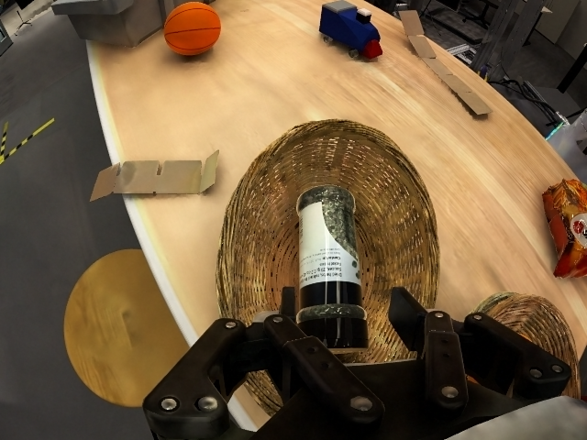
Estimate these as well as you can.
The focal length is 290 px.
Checking: how far is the bottle at (326, 217) from my camera right now?
214 mm
Is distance camera to the orange basketball at (202, 23) smaller than 700 mm? (Y/N)
Y
How far apart are the brown paper at (481, 108) and the bottle at (326, 217) in real space, point to point?
342 mm
depth check: the brown paper at (481, 108) vs the brown strip at (183, 181), which is farther
The brown paper
Depth to the point at (357, 183), please.
258 mm
